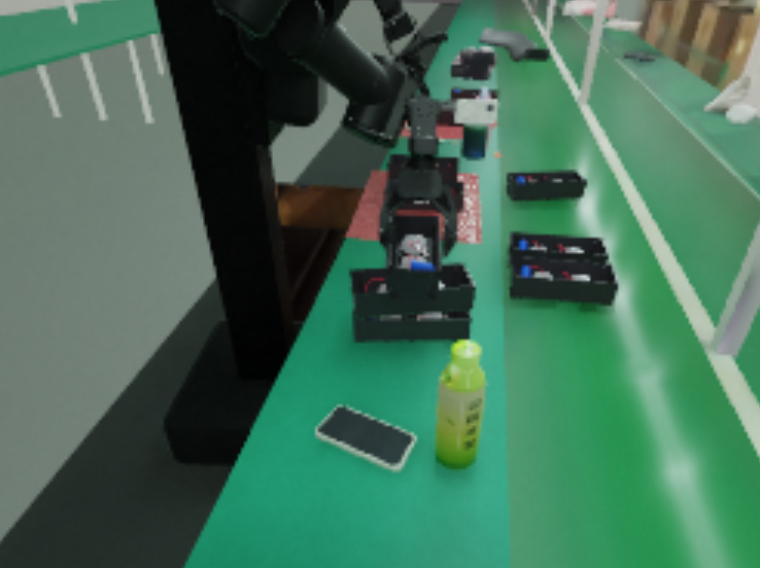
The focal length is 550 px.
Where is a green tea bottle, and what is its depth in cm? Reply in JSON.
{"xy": [455, 396], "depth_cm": 72.0}
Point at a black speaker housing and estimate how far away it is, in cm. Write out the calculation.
Location: (591, 288)
Opposite edges: (509, 277), (617, 284)
Span in pixels = √((617 − 509)² + (284 − 277)²) = 108 px
Physical span ≈ 22.3 cm
Distance from the camera = focal length × physical span ÷ span in pixels = 550 × 22.3 ÷ 108 = 113.6 cm
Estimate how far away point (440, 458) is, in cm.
80.3
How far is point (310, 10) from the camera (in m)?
0.753
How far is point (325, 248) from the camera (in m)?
1.989
